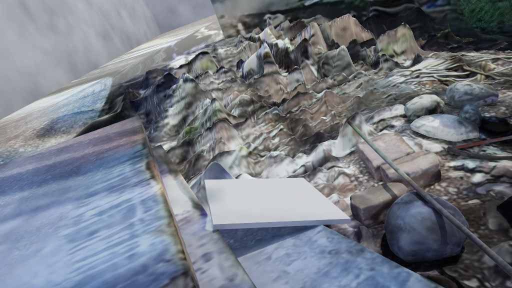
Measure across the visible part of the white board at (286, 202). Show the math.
Real size ~ 23.7 cm
Edges: (208, 204), (331, 202)
Apparent size = sqrt((331 - 208)**2 + (204 - 202)**2) = 123 px
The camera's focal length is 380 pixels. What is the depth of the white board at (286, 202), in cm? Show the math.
Depth = focal length * real size / apparent size = 380 * 23.7 / 123 = 73.2 cm
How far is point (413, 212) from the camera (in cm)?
59.1
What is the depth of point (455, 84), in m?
0.985
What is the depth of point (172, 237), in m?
0.526
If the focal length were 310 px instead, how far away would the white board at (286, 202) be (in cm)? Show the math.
Depth = focal length * real size / apparent size = 310 * 23.7 / 123 = 59.7 cm
